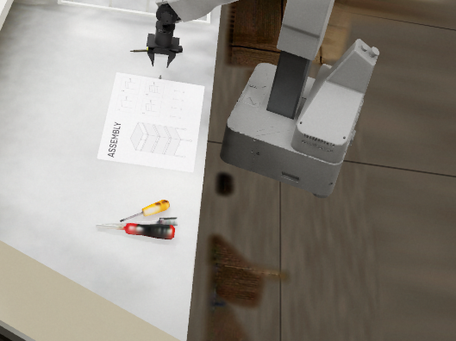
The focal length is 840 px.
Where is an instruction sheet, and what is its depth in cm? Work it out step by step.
Pixel: (146, 114)
Opposite edges: (107, 115), (198, 128)
Size in the image = sqrt((198 - 107)**2 + (128 - 115)**2) = 92 px
Real size ~ 28.6 cm
Distance = focal length * real size / size in the image = 840 * 28.6 / 92 = 261.1 cm
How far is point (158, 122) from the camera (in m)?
2.624
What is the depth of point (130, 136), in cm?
255.6
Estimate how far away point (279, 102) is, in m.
3.484
